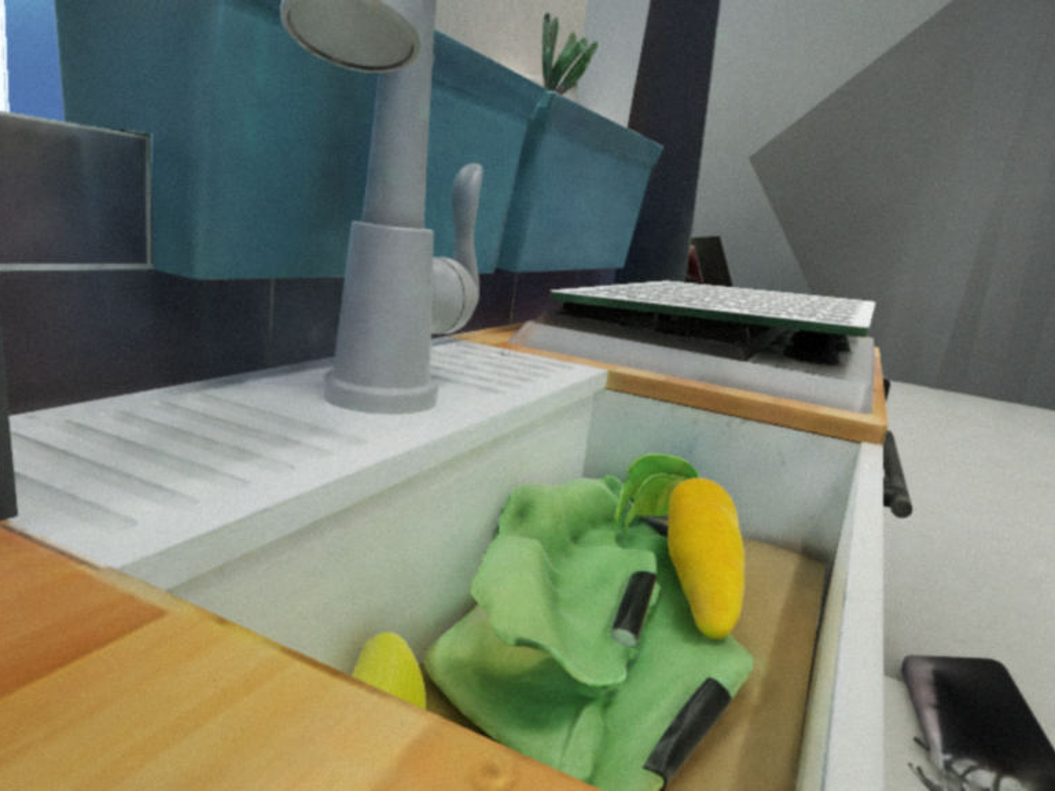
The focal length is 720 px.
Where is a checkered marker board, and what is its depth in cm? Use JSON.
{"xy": [849, 319], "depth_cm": 45.0}
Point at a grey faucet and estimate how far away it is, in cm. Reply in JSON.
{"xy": [400, 47], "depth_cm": 20.1}
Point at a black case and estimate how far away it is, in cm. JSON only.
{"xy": [967, 698], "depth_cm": 107.7}
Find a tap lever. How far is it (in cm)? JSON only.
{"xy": [469, 198], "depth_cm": 33.8}
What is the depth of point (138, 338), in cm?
28.2
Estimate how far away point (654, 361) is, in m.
0.455
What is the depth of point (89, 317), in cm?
26.3
